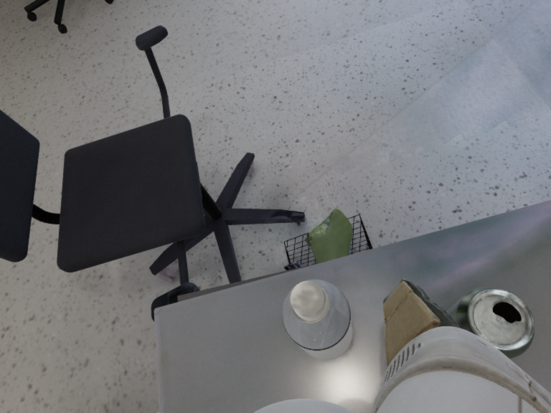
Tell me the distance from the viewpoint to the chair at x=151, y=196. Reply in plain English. The chair at x=151, y=196 appears at a camera distance of 1055 millimetres.
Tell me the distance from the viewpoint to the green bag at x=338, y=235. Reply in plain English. The green bag at x=338, y=235 appears at a camera distance of 1346 millimetres.
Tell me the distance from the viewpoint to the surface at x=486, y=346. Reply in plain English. The surface at x=486, y=346 appears at a camera distance of 181 millimetres.
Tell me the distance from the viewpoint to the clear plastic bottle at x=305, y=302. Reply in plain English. The clear plastic bottle at x=305, y=302 appears at a camera distance of 288 millimetres.
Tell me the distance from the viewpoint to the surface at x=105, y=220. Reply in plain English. The surface at x=105, y=220 appears at a camera distance of 1049 millimetres.
